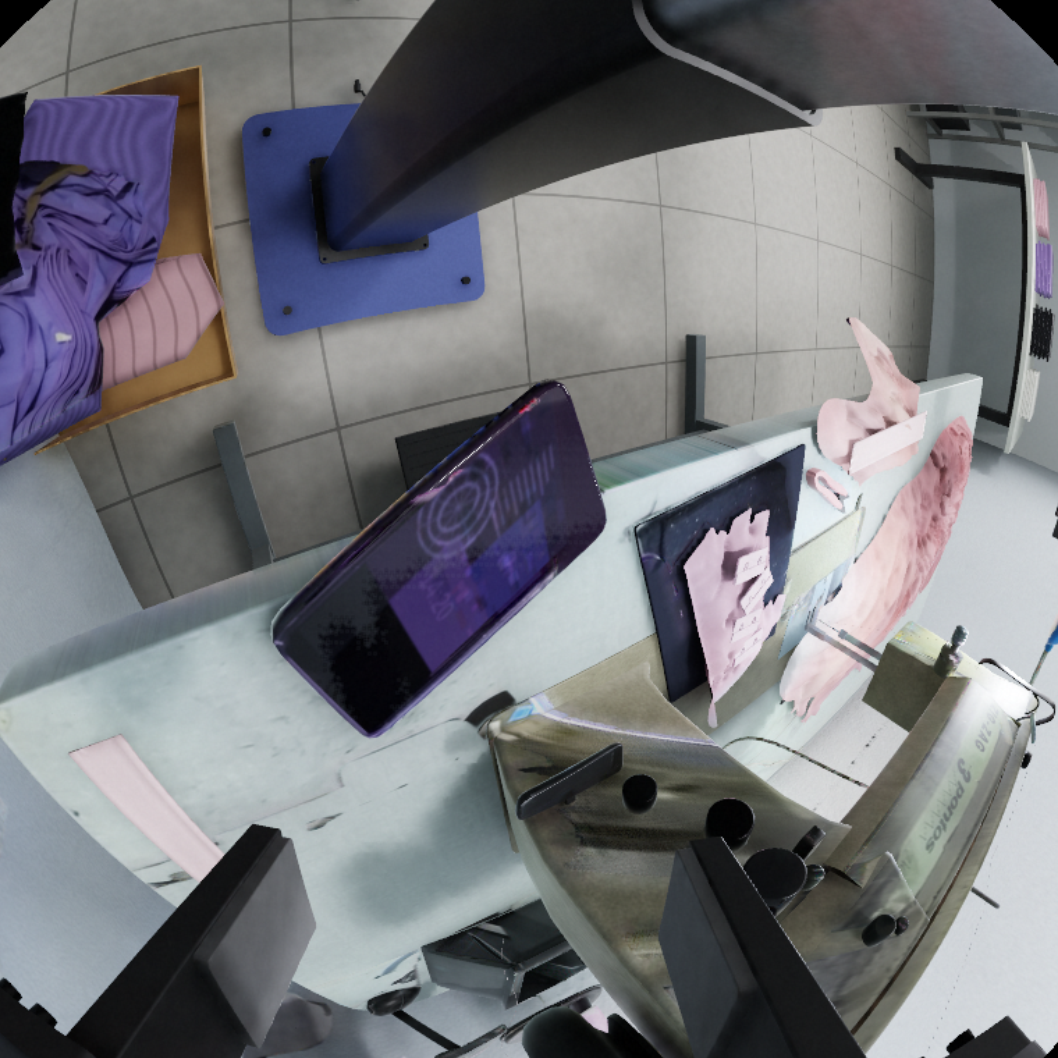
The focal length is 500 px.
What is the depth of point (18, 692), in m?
0.129
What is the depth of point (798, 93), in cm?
16.0
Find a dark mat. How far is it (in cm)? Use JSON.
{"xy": [677, 613], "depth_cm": 31.3}
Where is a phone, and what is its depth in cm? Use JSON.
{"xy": [504, 492], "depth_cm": 20.1}
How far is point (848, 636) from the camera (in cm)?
41.4
